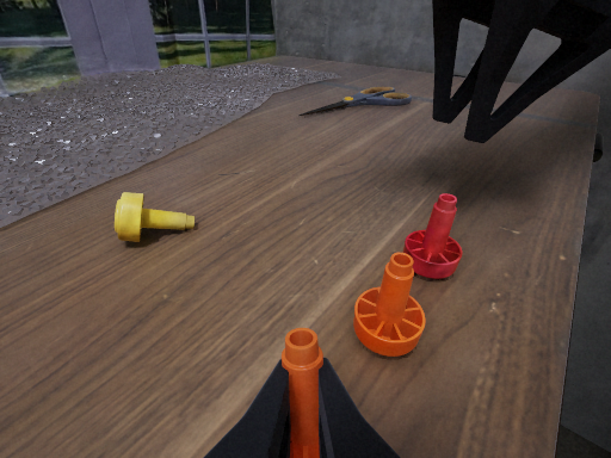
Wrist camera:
what is distance between the orange toy at 387,329 and the surface at 139,301
Answer:
They're about 13.8 cm apart.
If I'm looking through this camera, how far away is the yellow toy at 135,218?
Answer:
About 20.5 cm from the camera.
Depth of the textured sheet at 111,127 from the viewer?
Answer:
About 38.7 cm from the camera.
How far apart are the red toy at 439,252 and the yellow toy at 135,218 in real space, point to point?
Answer:
Close to 19.3 cm.
Let me know the depth of the red toy at 439,252.
Answer:
It's roughly 19.0 cm from the lens.
Which of these is closer to the viewer: the scissors at 386,94 or the orange toy at 387,329?
Answer:
Should be the orange toy.
Need the camera-distance difference: the surface at 86,319 minus the surface at 369,334.
Answer:
Depth difference is 2.6 cm.
